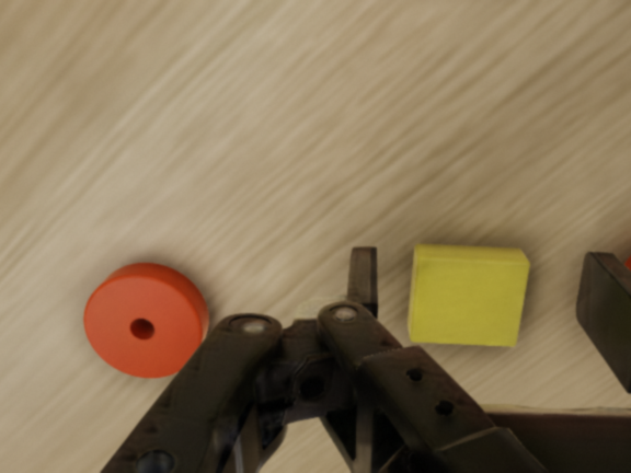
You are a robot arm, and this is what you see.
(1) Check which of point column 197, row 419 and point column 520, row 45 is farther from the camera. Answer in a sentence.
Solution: Point column 520, row 45 is further.
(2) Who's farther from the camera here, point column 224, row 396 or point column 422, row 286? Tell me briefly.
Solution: Point column 422, row 286, I'd say.
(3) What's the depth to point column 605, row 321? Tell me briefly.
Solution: Somewhere near 5.7 inches.
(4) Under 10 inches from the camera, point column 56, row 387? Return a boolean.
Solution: true
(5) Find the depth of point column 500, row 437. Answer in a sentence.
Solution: It's roughly 3.0 inches from the lens.
